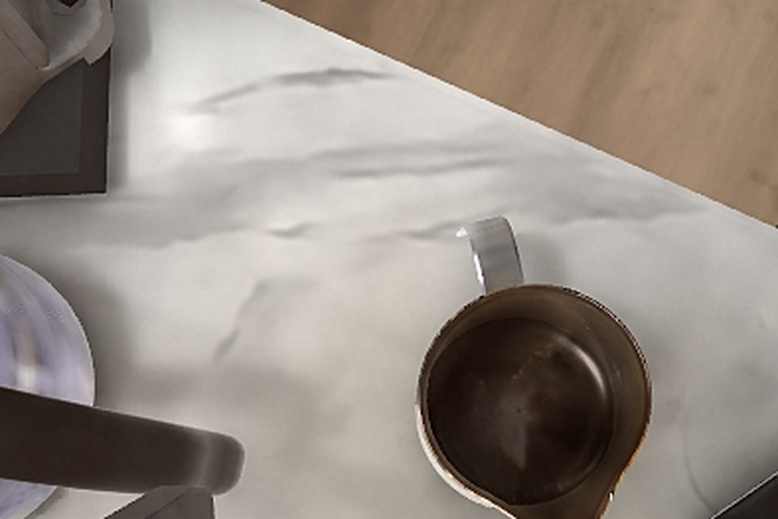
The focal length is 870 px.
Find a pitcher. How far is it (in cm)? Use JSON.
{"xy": [520, 395], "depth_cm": 33.1}
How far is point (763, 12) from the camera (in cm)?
125.9
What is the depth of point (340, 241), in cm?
34.6
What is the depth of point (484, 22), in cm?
125.9
